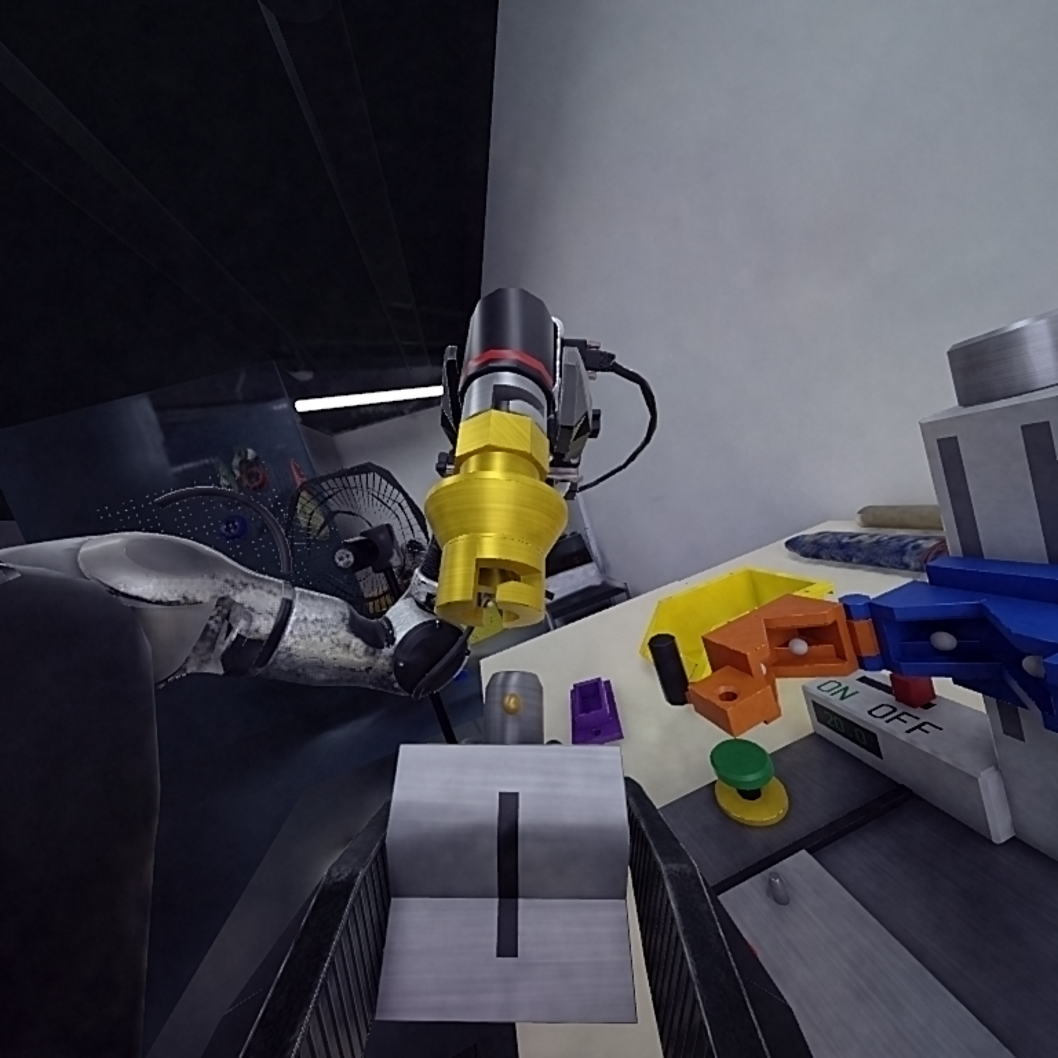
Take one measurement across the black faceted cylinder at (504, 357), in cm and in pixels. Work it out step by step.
Real span ≈ 3.3 cm
Edges: (465, 351), (553, 365)
Span in pixels = √((553 − 465)² + (365 − 351)²) = 89 px
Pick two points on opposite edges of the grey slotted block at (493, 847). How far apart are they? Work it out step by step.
Real span ≈ 4.6 cm
Edges: (385, 847), (630, 847)
Span in pixels = 630 − 385 = 245 px
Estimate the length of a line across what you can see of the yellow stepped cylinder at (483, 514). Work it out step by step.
Real span ≈ 4.1 cm
Edges: (424, 514), (567, 514)
Span in pixels = 567 − 424 = 143 px
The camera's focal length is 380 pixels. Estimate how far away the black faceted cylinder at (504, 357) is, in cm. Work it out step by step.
Distance = focal length × real span ÷ span in pixels = 380 × 3.3 ÷ 89 = 14.1 cm
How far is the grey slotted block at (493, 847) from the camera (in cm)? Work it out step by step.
Distance = focal length × real span ÷ span in pixels = 380 × 4.6 ÷ 245 = 7.1 cm
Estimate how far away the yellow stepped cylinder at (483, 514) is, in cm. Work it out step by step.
Distance = focal length × real span ÷ span in pixels = 380 × 4.1 ÷ 143 = 10.9 cm
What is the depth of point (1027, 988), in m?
0.142
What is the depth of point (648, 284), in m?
1.145
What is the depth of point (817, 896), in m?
0.183
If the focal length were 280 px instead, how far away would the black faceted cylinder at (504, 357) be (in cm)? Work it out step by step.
Distance = focal length × real span ÷ span in pixels = 280 × 3.3 ÷ 89 = 10.4 cm
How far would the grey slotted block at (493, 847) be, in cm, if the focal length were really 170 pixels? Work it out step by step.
Distance = focal length × real span ÷ span in pixels = 170 × 4.6 ÷ 245 = 3.2 cm
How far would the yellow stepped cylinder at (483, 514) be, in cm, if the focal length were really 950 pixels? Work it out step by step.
Distance = focal length × real span ÷ span in pixels = 950 × 4.1 ÷ 143 = 27.2 cm
